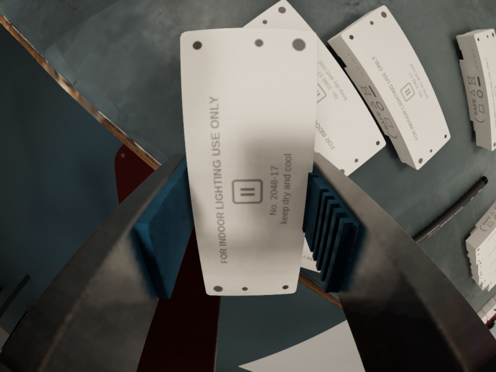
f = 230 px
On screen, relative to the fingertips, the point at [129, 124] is higher.
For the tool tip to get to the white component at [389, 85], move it 7.7 centimeters right, 4.3 centimeters up and 3.2 centimeters forward.
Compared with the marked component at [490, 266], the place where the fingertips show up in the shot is higher.
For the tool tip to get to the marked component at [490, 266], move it 32.7 centimeters right, 13.6 centimeters down and 3.4 centimeters forward.
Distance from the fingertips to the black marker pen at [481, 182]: 23.4 centimeters.
